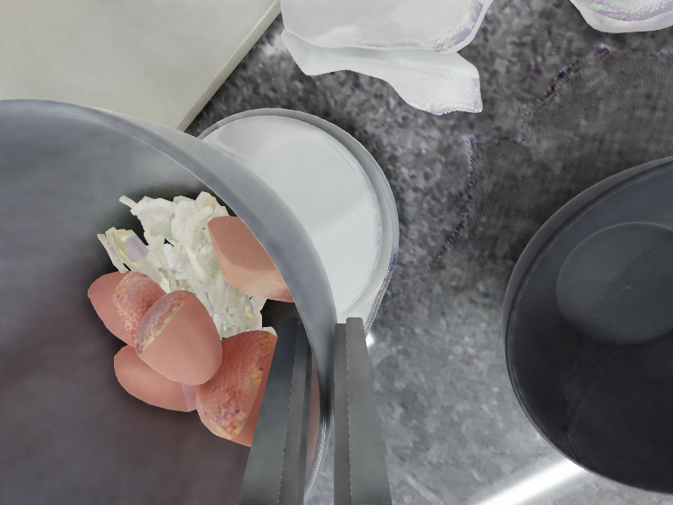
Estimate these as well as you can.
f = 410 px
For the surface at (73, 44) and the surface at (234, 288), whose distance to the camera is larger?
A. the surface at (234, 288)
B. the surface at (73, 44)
B.
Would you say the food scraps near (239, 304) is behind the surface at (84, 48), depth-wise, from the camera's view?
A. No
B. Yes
A.
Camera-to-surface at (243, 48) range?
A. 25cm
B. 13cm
A.
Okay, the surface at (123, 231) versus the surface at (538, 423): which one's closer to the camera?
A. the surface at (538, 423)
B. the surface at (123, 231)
B.
